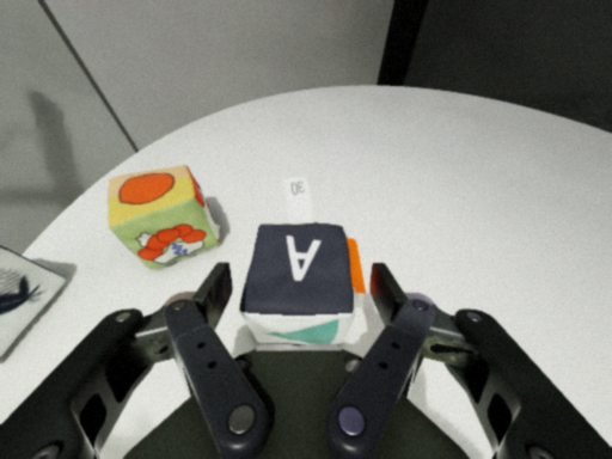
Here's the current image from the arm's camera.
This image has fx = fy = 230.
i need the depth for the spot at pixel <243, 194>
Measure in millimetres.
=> 332 millimetres
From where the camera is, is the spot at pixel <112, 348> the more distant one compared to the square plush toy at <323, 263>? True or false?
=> false
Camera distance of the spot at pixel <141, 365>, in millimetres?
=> 90 millimetres
